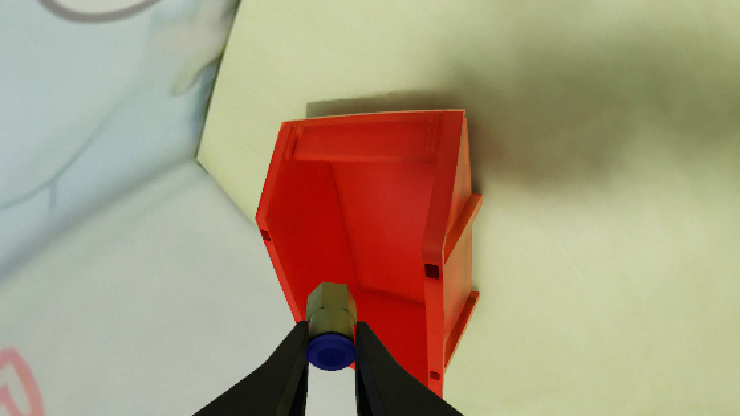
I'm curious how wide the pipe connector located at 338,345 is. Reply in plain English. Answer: It measures about 14 millimetres.
